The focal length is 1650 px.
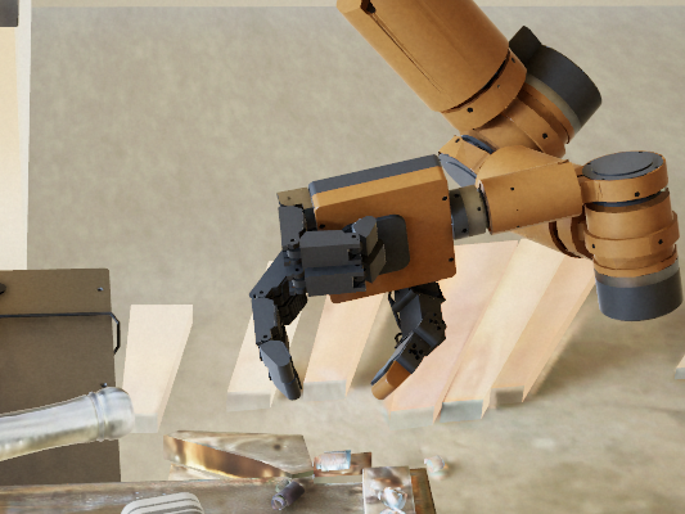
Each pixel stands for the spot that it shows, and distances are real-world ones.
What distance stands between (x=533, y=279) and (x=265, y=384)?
2.083ft

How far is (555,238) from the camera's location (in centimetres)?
155.6

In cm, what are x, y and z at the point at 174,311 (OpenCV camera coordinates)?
(-30.2, 9.8, 296.1)

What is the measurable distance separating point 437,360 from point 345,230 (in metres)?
1.459

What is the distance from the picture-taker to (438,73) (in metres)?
1.642

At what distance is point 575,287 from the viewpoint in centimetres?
313.2

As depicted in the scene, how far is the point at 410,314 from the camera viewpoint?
1.510 m

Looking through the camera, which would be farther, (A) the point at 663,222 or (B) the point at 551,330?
(B) the point at 551,330

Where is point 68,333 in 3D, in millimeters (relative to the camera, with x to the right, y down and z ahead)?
(-365, 102, 2205)

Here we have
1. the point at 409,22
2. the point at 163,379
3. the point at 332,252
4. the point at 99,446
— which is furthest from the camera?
the point at 163,379

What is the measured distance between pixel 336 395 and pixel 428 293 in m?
1.307

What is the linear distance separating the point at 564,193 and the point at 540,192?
22 millimetres

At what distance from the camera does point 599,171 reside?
1.472m

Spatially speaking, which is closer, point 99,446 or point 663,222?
point 663,222

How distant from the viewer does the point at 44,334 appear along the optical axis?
219.8cm

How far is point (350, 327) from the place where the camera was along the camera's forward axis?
295.0 centimetres

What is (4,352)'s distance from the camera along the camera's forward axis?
2.155 m
